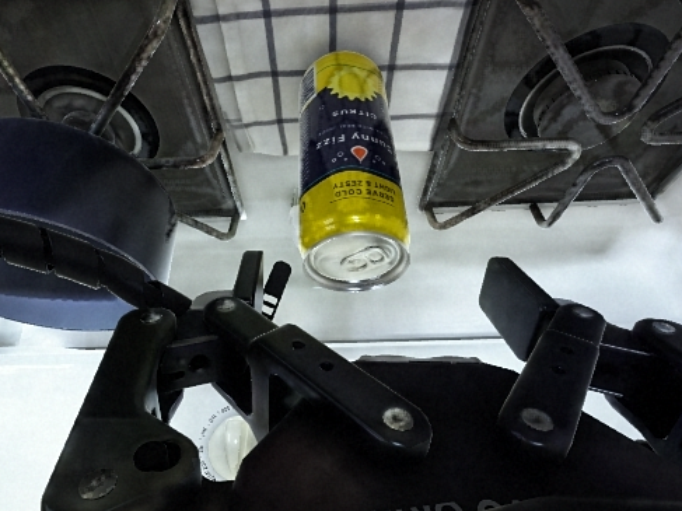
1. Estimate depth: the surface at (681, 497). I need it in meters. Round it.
0.07 meters
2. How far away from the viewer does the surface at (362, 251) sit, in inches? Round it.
8 inches
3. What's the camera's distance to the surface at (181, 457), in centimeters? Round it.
7 centimeters
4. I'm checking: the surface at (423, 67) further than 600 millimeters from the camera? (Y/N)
N
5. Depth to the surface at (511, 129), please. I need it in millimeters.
364 millimeters
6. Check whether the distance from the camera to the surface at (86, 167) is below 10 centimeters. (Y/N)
N
